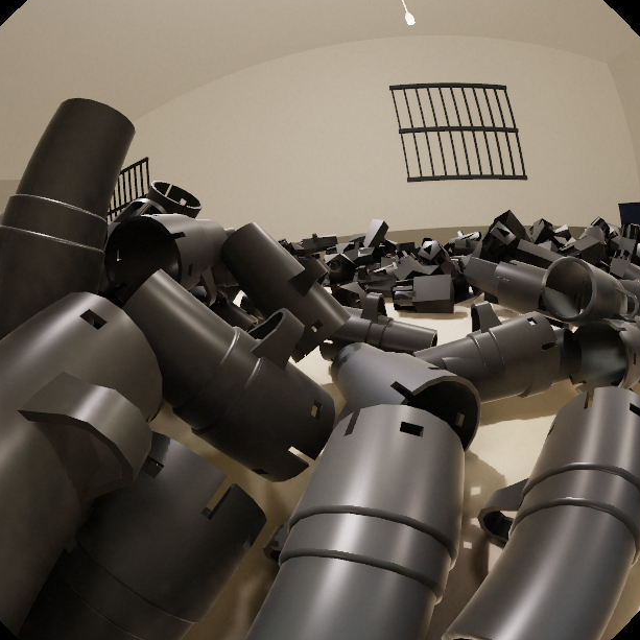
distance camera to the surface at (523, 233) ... 20.0 centimetres.
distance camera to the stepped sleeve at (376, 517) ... 2.7 centimetres.
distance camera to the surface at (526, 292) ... 10.9 centimetres.
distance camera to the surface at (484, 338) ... 7.8 centimetres.
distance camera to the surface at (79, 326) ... 2.9 centimetres.
